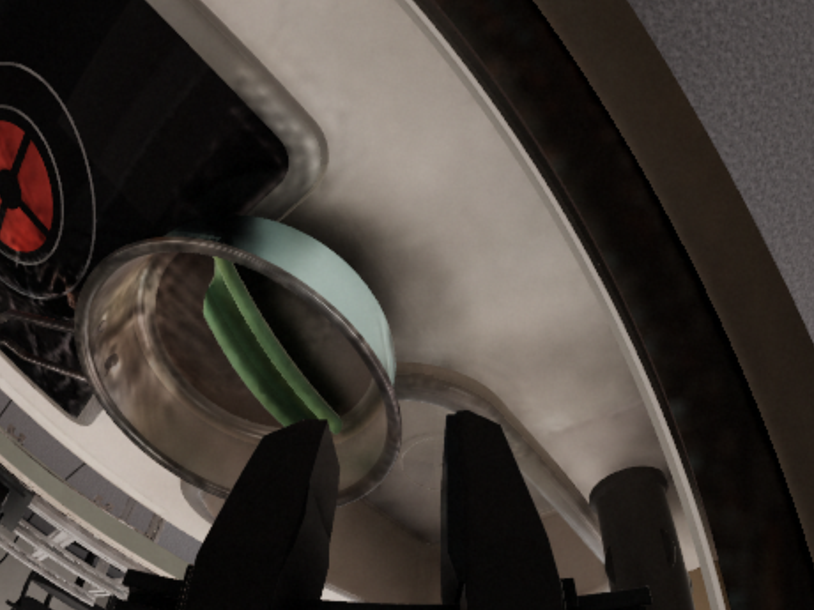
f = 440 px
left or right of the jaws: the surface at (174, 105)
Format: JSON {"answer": "left"}
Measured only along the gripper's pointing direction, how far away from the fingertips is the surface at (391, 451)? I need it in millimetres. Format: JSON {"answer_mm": 8}
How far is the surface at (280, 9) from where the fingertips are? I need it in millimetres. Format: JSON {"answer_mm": 106}
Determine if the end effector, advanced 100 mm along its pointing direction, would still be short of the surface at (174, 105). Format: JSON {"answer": false}
